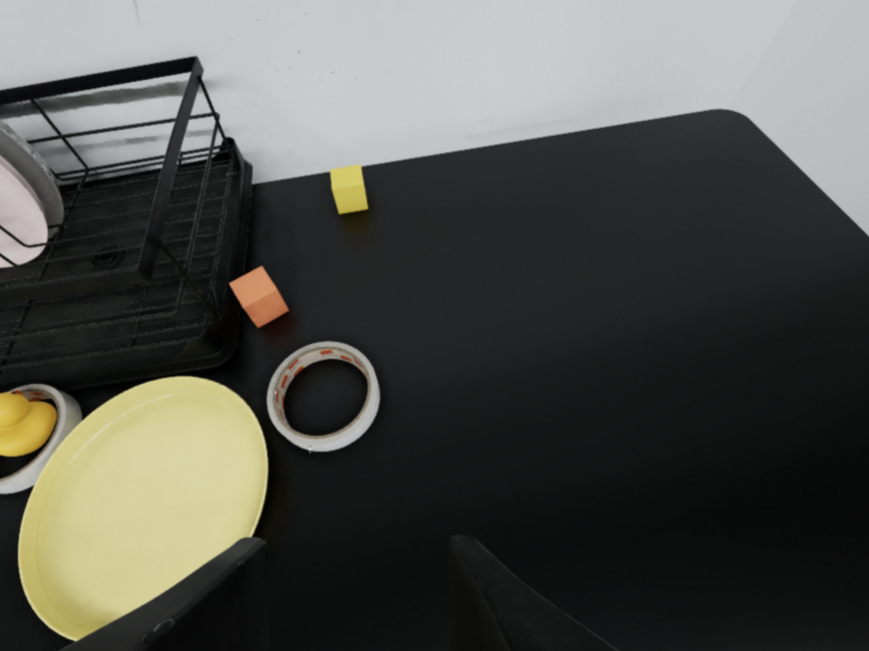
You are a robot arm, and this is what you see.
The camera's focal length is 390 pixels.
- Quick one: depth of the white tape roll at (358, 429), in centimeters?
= 29.9
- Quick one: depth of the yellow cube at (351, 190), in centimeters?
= 41.8
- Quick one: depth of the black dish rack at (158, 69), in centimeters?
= 40.1
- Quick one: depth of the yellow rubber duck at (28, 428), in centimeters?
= 32.2
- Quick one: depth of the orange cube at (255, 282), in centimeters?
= 35.8
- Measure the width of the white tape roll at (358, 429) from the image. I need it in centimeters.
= 9.1
